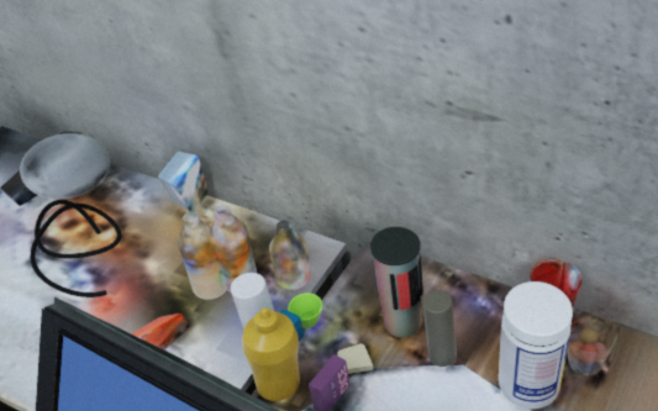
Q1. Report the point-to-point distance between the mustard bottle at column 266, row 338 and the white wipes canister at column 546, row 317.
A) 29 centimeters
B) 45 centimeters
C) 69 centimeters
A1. B

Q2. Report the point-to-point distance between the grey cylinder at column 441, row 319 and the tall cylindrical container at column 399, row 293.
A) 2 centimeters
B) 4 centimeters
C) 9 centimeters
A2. C

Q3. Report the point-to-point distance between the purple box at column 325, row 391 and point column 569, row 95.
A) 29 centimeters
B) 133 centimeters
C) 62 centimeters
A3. C

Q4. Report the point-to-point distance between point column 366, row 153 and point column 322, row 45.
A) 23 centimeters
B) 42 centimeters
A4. A

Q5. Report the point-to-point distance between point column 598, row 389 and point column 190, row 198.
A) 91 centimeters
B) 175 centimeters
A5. A

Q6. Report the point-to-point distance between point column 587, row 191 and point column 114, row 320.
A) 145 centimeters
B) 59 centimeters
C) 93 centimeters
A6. C

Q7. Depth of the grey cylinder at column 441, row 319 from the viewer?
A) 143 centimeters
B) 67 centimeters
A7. A

